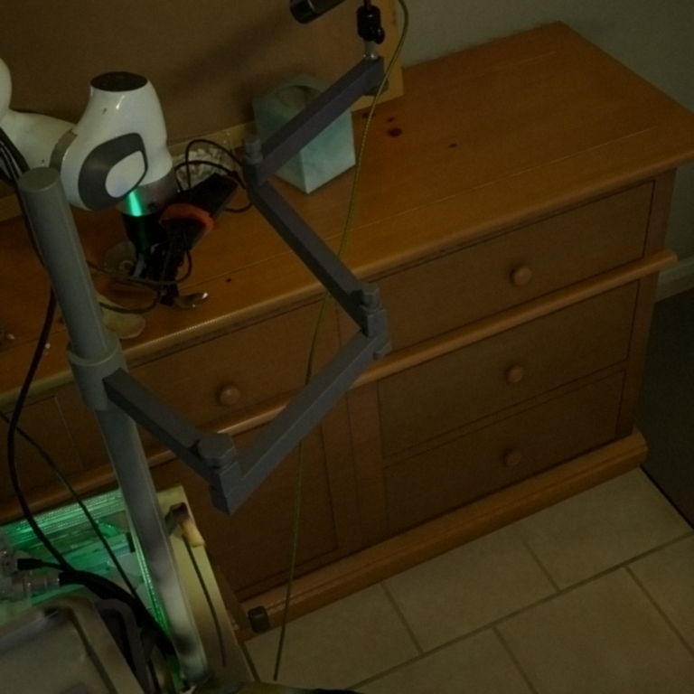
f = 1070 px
depth from camera for point [623, 530]
About 2.27 m
How far away from the viewer does point [302, 201] sit?
About 1.73 m
Quick one: point [586, 29] or point [520, 254], which is farther out from the camera?
Point [586, 29]
